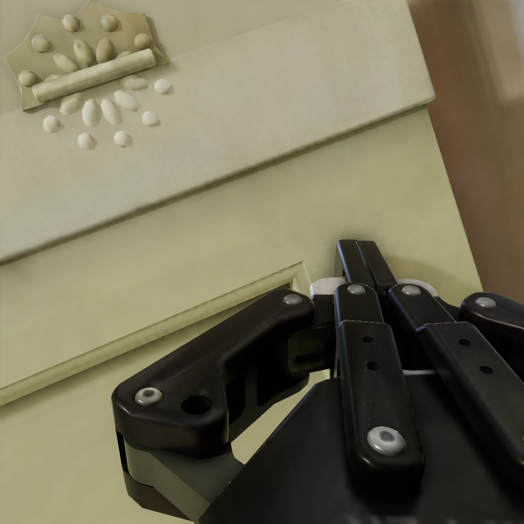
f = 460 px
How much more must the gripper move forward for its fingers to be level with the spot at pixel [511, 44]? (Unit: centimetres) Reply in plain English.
Along where the gripper points, the separation between its tips and the spot at pixel [511, 44] is 9.6cm.
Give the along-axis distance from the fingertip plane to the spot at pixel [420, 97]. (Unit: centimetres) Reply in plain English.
Along the tool axis, the spot at pixel [420, 97] sits beyond the tool tip by 2.9cm.
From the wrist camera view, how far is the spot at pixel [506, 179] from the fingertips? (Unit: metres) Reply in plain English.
From the fingertips, the distance to the spot at pixel [506, 179] comes to 0.147m.
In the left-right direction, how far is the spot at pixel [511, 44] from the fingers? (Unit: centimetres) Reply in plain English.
I need to move sideways to line up with the spot at pixel [511, 44], and the move is 8.7cm right.
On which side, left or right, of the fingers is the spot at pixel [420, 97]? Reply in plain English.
In the photo, the spot at pixel [420, 97] is found to the right of the gripper.
